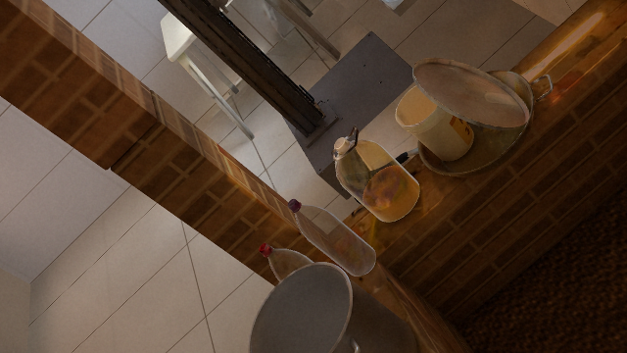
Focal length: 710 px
1. For the log: distance between the round metal tray at <454, 90> and the yellow liquid bottle at <402, 191>? Give it in meters. Use a full sentence.
The round metal tray at <454, 90> and the yellow liquid bottle at <402, 191> are 0.32 m apart.
2. Estimate how far from the lens the yellow liquid bottle at <402, 191> is. Give it in meters. Use a full sentence.
The distance between the lens and the yellow liquid bottle at <402, 191> is 2.03 m.
3. Please identify which of the clear empty bottle at <362, 256> and point <368, 113> is nearest the camera. Use a full sentence.
Looking at the clear empty bottle at <362, 256> and point <368, 113>, the camera sits closer to the clear empty bottle at <362, 256>.
4. Judging by depth only, is point <56, 115> nearer to the viewer than the round metal tray at <454, 90>? Return a boolean.
True
5. In three-dimensional space, how far apart are point <0, 14> and the clear empty bottle at <362, 256>? Give it in meters. Use a full sentence.
The Euclidean distance from point <0, 14> to the clear empty bottle at <362, 256> measures 1.11 m.
